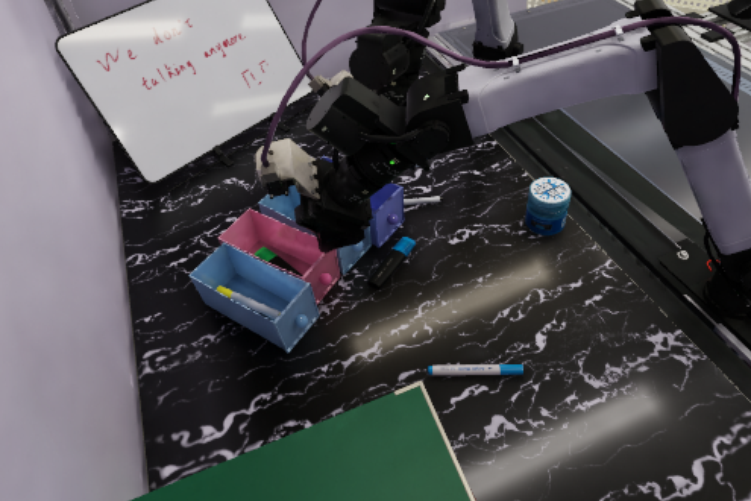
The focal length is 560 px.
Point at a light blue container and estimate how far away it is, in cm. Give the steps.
Location: (245, 280)
Edges: (203, 261), (310, 325)
Size in pixels = √((310 − 203)² + (325 − 261)²) = 125 px
Physical size ≈ 18.6 cm
Distance = focal length × physical size ÷ size in pixels = 560 × 18.6 ÷ 125 = 83.3 cm
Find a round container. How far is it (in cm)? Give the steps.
Location: (537, 226)
Edges: (525, 217), (565, 222)
Size in pixels = √((565 − 525)² + (222 − 217)²) = 40 px
Physical size ≈ 6.2 cm
Distance = focal length × physical size ÷ size in pixels = 560 × 6.2 ÷ 40 = 86.8 cm
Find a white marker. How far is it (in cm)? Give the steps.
Location: (454, 369)
Edges: (428, 369), (500, 369)
Size in pixels = 500 − 428 = 72 px
Physical size ≈ 9.3 cm
Distance = focal length × physical size ÷ size in pixels = 560 × 9.3 ÷ 72 = 72.3 cm
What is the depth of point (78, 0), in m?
1.086
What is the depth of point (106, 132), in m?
1.257
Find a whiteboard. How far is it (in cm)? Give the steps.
Location: (204, 66)
Edges: (104, 124), (282, 25)
Size in pixels = √((282 − 104)² + (124 − 25)²) = 204 px
Physical size ≈ 41.7 cm
Distance = focal length × physical size ÷ size in pixels = 560 × 41.7 ÷ 204 = 114.5 cm
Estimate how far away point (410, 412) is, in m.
0.577
